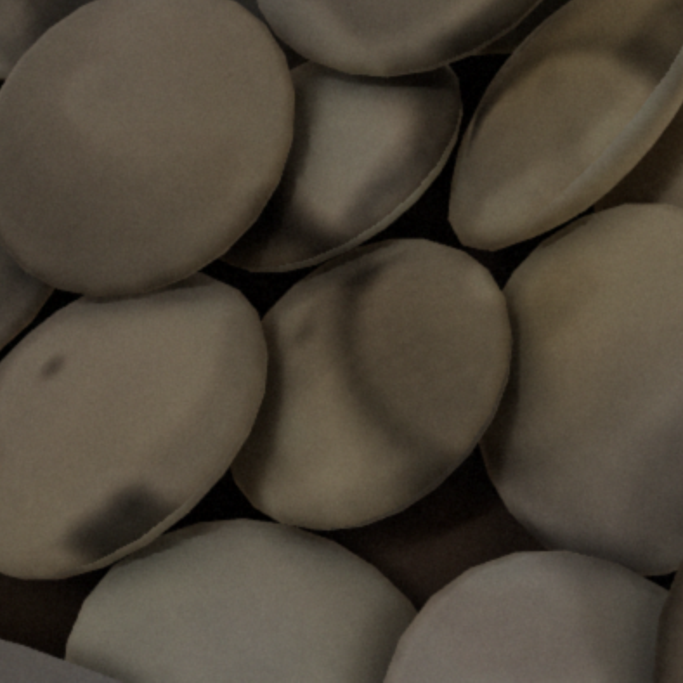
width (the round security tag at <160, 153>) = 44 mm
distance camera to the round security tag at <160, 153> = 191 mm
